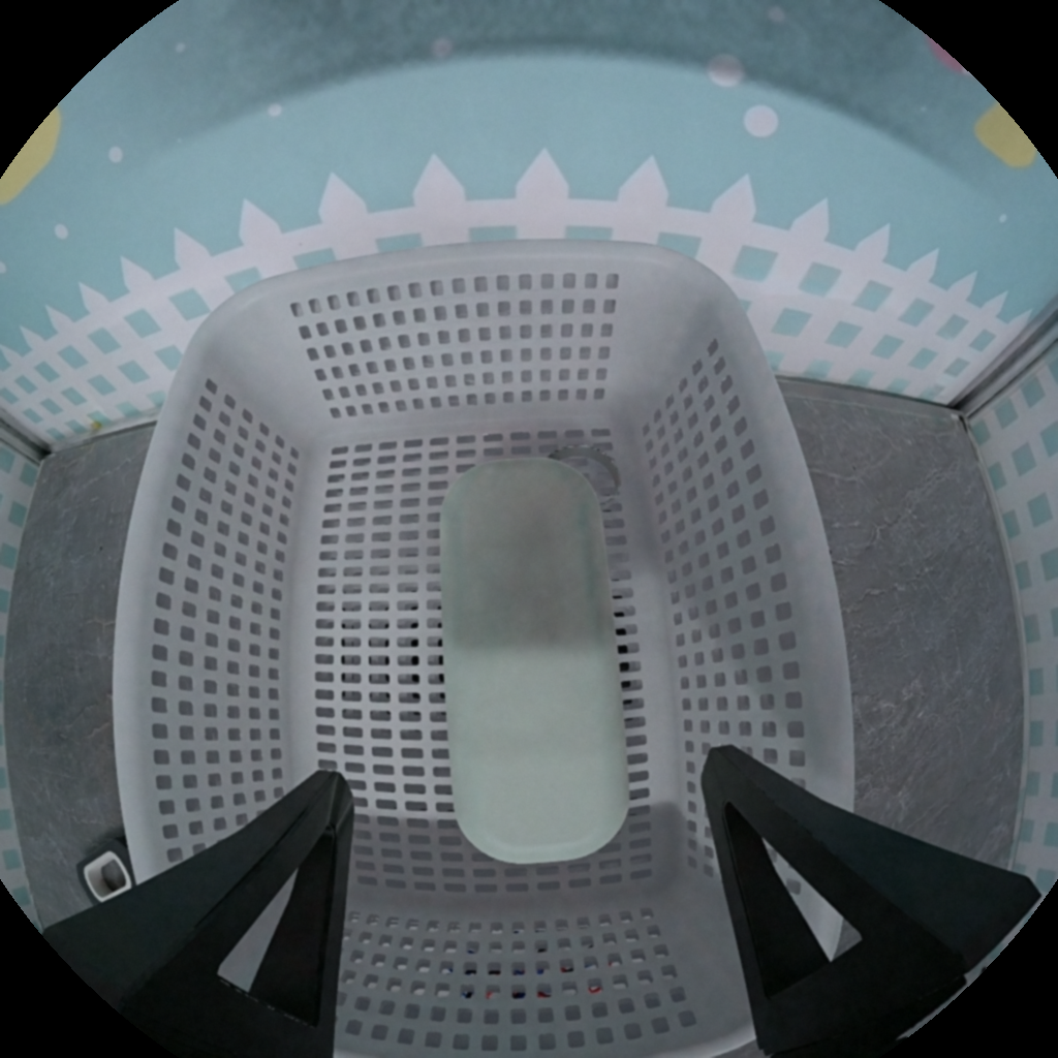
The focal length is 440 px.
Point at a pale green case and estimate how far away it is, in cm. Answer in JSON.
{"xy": [532, 514], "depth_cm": 18.8}
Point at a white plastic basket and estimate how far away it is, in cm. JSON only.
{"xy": [247, 325], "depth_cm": 17.6}
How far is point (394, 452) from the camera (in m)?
0.25
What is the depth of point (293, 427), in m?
0.23
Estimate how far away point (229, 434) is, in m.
0.18
